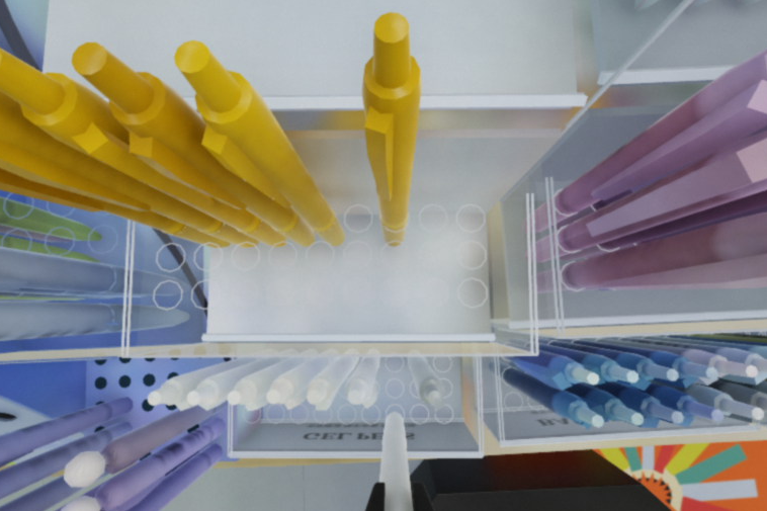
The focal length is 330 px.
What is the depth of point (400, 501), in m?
0.102
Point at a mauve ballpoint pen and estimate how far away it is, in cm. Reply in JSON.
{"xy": [714, 172], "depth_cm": 7.0}
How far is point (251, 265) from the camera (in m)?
0.193
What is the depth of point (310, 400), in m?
0.132
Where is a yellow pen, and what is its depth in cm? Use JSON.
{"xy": [386, 71], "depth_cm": 5.7}
